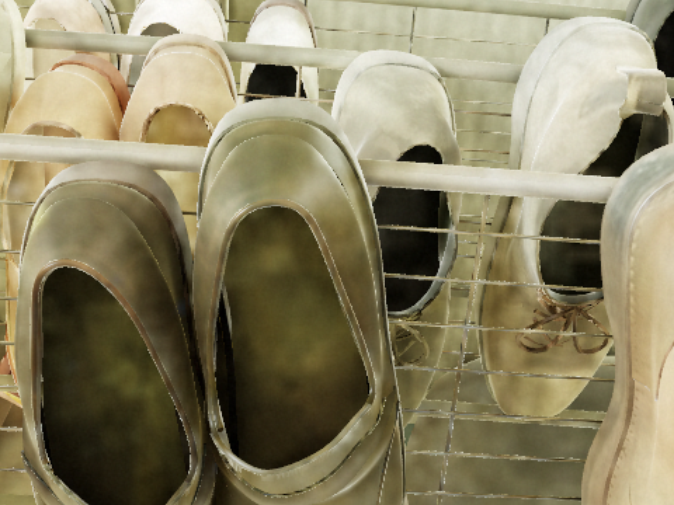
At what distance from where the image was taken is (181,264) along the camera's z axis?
493 millimetres

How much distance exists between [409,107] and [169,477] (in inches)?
10.28

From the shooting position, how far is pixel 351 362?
1.715 feet

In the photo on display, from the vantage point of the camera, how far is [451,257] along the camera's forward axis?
0.633m

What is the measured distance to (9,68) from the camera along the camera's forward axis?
2.170ft

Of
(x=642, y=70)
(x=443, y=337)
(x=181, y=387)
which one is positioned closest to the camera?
(x=181, y=387)

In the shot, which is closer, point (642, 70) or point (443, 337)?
point (642, 70)

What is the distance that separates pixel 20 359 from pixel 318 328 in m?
0.143

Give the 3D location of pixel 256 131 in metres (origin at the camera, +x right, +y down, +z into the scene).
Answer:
(-0.035, -0.053, 0.451)

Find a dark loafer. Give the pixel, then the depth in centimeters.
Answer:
[316,275], 50.0 centimeters

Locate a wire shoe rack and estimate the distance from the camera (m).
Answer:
(535, 181), 0.512 m

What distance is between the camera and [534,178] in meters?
0.512

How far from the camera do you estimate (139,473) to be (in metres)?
0.547

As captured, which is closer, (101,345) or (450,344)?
(101,345)

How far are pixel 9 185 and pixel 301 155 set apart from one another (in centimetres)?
31.2

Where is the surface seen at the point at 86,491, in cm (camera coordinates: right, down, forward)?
(-13.5, 12.9, 55.3)

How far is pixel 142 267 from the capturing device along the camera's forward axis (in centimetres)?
44.3

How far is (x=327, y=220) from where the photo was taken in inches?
16.95

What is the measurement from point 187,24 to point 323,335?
0.373 metres
